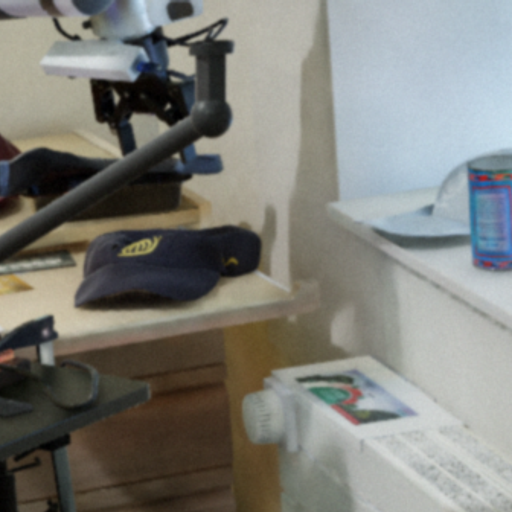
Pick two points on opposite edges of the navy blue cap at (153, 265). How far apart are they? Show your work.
Physical size ≈ 21.4 cm
Edge pixels: (84, 269), (260, 260)
Size in the image = sqrt((260 - 84)^2 + (269 - 260)^2) = 176 px
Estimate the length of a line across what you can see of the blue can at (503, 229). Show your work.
Physical size ≈ 13.0 cm
Edge pixels: (500, 155), (506, 271)
Size in the image = sqrt((506 - 500)^2 + (271 - 155)^2) = 116 px
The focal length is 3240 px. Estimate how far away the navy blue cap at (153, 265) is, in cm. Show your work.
Distance = focal length * physical size / size in the image = 3240 * 21.4 / 176 = 394.0 cm
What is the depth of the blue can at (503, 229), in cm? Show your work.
Distance = focal length * physical size / size in the image = 3240 * 13.0 / 116 = 363.1 cm
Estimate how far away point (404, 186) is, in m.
3.920
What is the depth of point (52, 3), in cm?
362.5
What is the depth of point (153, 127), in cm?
464.5
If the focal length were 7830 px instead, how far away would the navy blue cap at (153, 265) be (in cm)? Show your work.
Distance = focal length * physical size / size in the image = 7830 * 21.4 / 176 = 952.1 cm
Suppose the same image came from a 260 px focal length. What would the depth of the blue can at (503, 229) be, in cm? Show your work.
Distance = focal length * physical size / size in the image = 260 * 13.0 / 116 = 29.1 cm
